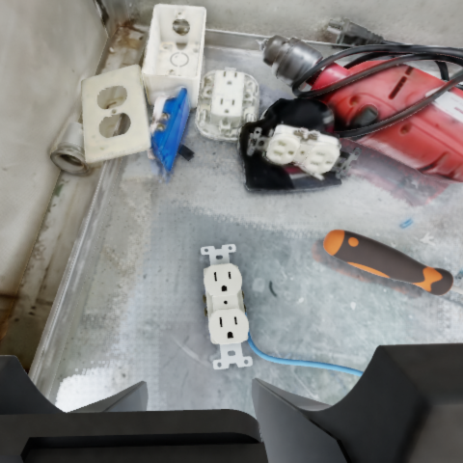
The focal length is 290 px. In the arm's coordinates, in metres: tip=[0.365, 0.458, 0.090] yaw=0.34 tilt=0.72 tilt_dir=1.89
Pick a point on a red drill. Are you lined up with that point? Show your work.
Red drill: at (425, 133)
Where the gripper would land, going straight down: (196, 360)
Error right in the picture ≈ 0.225 m
Error up in the picture ≈ 0.199 m
Picture right, in the arm's axes = (cos(yaw), sin(yaw)) = (cos(0.34), sin(0.34)) = (0.943, 0.333)
Picture up, in the arm's axes = (-sin(yaw), cos(yaw)) = (-0.333, 0.943)
Move = error right * picture right + error up * picture up = 0.225 * (0.943, 0.333) + 0.199 * (-0.333, 0.943) = (0.146, 0.263) m
New position = tip + move = (0.365, 0.458) + (0.146, 0.263) = (0.511, 0.721) m
Distance to move = sqrt(0.146^2 + 0.263^2) = 0.301 m
Lined up (within 0.02 m)? 0.301 >= 0.02, so no
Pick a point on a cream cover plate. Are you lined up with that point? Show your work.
Cream cover plate: at (132, 139)
Where the gripper would land, going straight down: (196, 360)
Error right in the picture ≈ -0.059 m
Error up in the picture ≈ 0.213 m
Picture right, in the arm's axes = (cos(yaw), sin(yaw)) = (cos(0.34), sin(0.34)) = (0.943, 0.333)
Picture up, in the arm's axes = (-sin(yaw), cos(yaw)) = (-0.333, 0.943)
Move = error right * picture right + error up * picture up = -0.059 * (0.943, 0.333) + 0.213 * (-0.333, 0.943) = (-0.127, 0.181) m
New position = tip + move = (0.365, 0.458) + (-0.127, 0.181) = (0.238, 0.639) m
Distance to move = sqrt((-0.127)^2 + 0.181^2) = 0.221 m
Lined up (within 0.02 m)? 0.221 >= 0.02, so no
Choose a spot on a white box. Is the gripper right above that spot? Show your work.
White box: at (169, 65)
Where the gripper would land, going straight down: (196, 360)
Error right in the picture ≈ -0.024 m
Error up in the picture ≈ 0.342 m
Picture right, in the arm's axes = (cos(yaw), sin(yaw)) = (cos(0.34), sin(0.34)) = (0.943, 0.333)
Picture up, in the arm's axes = (-sin(yaw), cos(yaw)) = (-0.333, 0.943)
Move = error right * picture right + error up * picture up = -0.024 * (0.943, 0.333) + 0.342 * (-0.333, 0.943) = (-0.137, 0.315) m
New position = tip + move = (0.365, 0.458) + (-0.137, 0.315) = (0.228, 0.773) m
Distance to move = sqrt((-0.137)^2 + 0.315^2) = 0.344 m
Lined up (within 0.02 m)? 0.344 >= 0.02, so no
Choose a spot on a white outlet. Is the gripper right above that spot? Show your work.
White outlet: at (235, 95)
Where the gripper would land, going straight down: (196, 360)
Error right in the picture ≈ 0.052 m
Error up in the picture ≈ 0.275 m
Picture right, in the arm's axes = (cos(yaw), sin(yaw)) = (cos(0.34), sin(0.34)) = (0.943, 0.333)
Picture up, in the arm's axes = (-sin(yaw), cos(yaw)) = (-0.333, 0.943)
Move = error right * picture right + error up * picture up = 0.052 * (0.943, 0.333) + 0.275 * (-0.333, 0.943) = (-0.043, 0.277) m
New position = tip + move = (0.365, 0.458) + (-0.043, 0.277) = (0.322, 0.735) m
Distance to move = sqrt((-0.043)^2 + 0.277^2) = 0.280 m
Lined up (within 0.02 m)? 0.280 >= 0.02, so no
